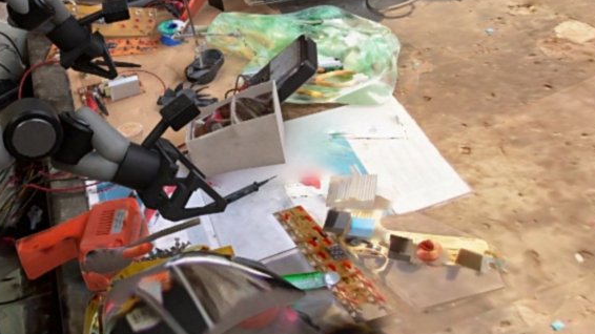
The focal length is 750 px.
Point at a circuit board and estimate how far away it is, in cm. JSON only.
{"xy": [315, 245], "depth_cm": 109.7}
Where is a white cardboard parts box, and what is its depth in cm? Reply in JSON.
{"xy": [222, 126], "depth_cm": 118.0}
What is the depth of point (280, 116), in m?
1.265
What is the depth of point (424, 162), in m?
1.245
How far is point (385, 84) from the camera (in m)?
1.383
